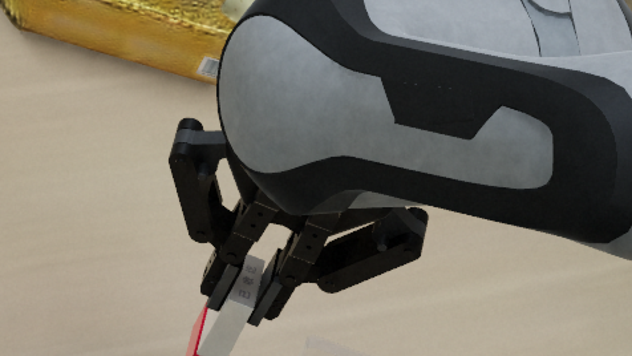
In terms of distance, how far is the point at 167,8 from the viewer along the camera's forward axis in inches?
79.09

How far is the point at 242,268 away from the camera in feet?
5.531

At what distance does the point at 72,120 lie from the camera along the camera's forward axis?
2.001 metres

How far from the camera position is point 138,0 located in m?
2.005

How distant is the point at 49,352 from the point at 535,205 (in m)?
0.645

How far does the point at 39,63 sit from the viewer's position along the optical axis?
2019 mm

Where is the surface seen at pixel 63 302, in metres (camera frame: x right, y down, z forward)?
(-0.138, 0.068, 1.917)

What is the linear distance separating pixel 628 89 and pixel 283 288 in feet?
1.482

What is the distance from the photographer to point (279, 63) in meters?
1.401

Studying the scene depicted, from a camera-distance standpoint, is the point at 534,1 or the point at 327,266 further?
the point at 327,266

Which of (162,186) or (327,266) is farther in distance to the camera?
(162,186)

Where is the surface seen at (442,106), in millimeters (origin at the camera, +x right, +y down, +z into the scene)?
(48, -27, 1329)

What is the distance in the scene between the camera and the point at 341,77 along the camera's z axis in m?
1.378

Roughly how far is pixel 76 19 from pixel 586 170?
785mm

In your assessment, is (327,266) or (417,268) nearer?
(327,266)

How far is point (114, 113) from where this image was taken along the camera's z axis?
2.016 metres

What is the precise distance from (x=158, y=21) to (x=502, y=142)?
72.8 cm

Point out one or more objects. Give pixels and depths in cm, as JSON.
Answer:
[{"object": "gold biscuit packet", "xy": [173, 35], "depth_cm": 201.9}]
